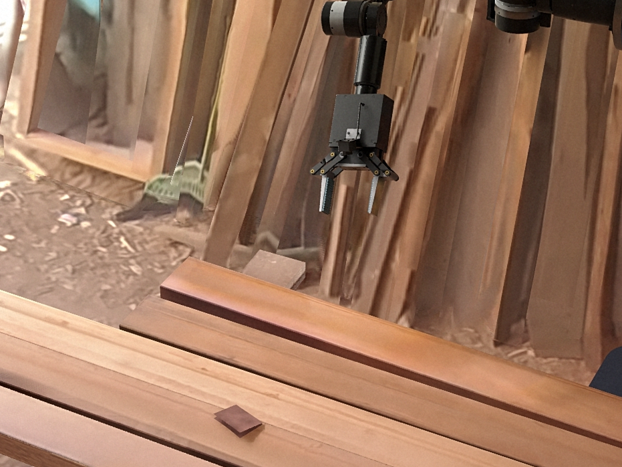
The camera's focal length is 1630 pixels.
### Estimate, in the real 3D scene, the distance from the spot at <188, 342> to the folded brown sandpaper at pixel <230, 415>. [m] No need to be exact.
0.2 m

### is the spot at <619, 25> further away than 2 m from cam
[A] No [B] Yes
[B] Yes

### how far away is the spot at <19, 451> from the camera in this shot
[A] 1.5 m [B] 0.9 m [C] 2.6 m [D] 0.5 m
[C] 2.6 m

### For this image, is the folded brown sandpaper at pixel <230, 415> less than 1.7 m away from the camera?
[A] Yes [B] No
[B] No

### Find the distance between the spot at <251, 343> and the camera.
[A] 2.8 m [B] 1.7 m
[A] 2.8 m

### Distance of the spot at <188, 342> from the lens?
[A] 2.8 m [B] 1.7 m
[A] 2.8 m

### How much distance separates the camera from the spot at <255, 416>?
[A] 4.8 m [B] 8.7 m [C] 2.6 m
[C] 2.6 m

